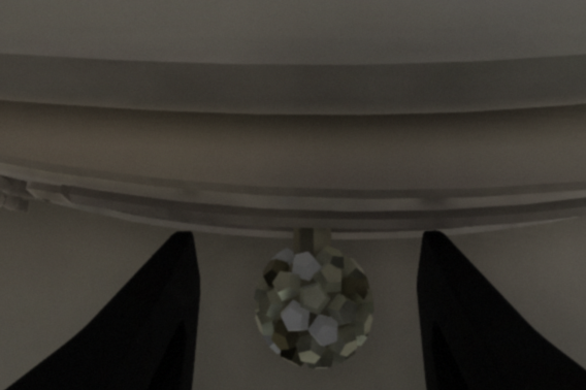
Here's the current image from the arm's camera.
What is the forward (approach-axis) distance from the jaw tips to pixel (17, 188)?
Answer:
11 millimeters.
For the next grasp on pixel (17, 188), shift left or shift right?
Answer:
Left.
